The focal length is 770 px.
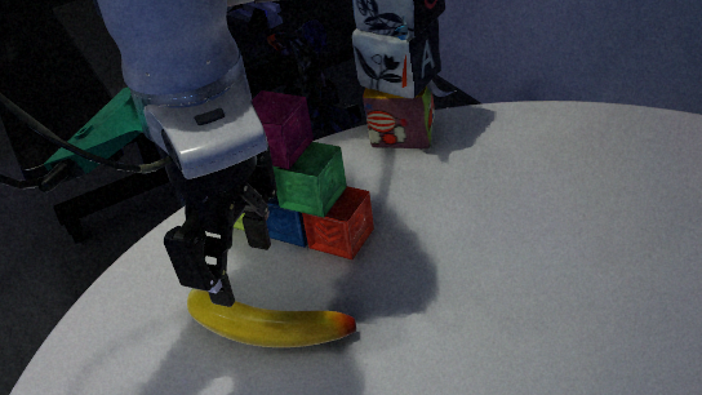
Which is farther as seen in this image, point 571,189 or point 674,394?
point 571,189

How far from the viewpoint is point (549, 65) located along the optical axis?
79.19 inches

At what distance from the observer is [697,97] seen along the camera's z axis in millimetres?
1637

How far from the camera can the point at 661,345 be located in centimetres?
69.6

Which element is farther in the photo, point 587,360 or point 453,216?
point 453,216

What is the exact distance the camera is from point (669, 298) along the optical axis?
2.415ft

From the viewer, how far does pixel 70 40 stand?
1237 millimetres

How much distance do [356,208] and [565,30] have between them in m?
1.286

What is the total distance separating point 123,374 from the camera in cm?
72.9

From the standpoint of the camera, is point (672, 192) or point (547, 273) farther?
point (672, 192)

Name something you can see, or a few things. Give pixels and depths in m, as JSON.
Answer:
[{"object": "white block", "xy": [417, 70], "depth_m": 0.890}, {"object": "red-orange block", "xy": [349, 236], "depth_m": 0.798}, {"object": "multicolored soft block", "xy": [399, 119], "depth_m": 0.936}, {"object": "green block", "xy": [302, 195], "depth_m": 0.789}, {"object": "yellow banana", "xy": [288, 327], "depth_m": 0.714}]

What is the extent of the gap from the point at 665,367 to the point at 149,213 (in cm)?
168.8

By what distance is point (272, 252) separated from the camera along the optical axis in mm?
842

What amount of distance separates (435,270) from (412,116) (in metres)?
0.219

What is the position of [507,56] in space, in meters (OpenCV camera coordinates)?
(0.432, -0.391, 2.151)

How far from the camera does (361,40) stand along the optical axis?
891mm

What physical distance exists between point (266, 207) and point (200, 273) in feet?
0.373

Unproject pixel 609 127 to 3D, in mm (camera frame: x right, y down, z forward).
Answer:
(313, -86, 955)
